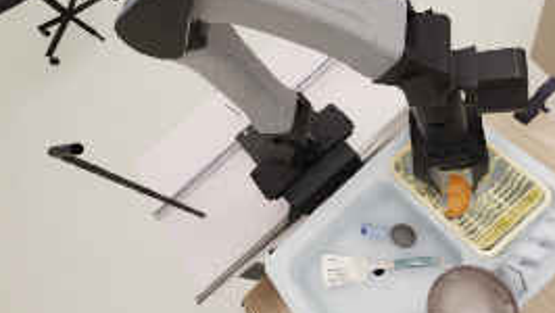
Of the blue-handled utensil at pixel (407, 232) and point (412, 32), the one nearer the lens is point (412, 32).
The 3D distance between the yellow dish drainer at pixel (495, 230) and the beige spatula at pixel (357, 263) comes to 20.5 centimetres.
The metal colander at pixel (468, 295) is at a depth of 46.6 centimetres.
